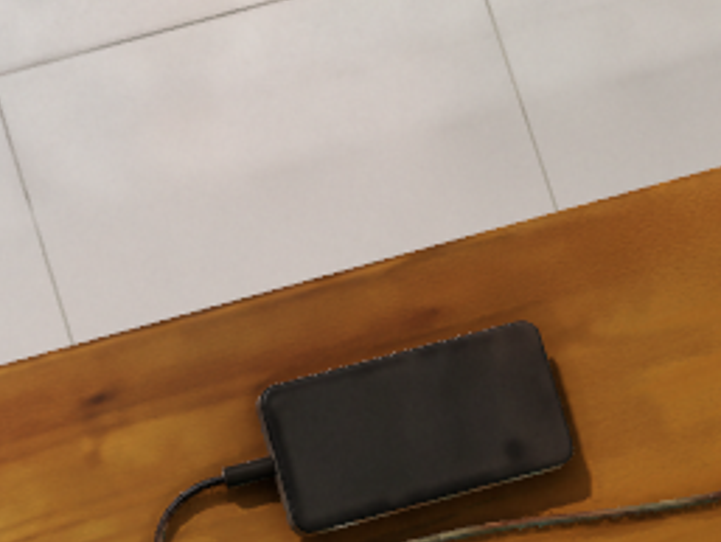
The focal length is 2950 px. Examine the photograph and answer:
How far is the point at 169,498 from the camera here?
1497 mm

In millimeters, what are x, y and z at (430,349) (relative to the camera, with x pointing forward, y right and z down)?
(1511, 36, 40)

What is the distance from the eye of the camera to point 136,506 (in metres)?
1.493

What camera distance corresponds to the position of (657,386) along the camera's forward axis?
154.9cm

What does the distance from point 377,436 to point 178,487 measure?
0.342ft

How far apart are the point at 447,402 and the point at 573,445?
76 mm

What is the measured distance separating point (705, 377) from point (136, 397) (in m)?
0.300

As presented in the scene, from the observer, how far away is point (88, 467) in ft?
4.900

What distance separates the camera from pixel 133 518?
4.895 feet

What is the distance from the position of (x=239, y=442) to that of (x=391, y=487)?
0.082m

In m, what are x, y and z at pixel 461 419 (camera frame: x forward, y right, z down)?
(1.506, 0.052, 0.076)

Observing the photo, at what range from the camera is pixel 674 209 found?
157.1 centimetres

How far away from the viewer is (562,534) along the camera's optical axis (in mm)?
1525

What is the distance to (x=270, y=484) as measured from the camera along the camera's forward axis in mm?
1506

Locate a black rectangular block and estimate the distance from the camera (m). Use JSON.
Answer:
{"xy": [419, 442], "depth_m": 1.501}
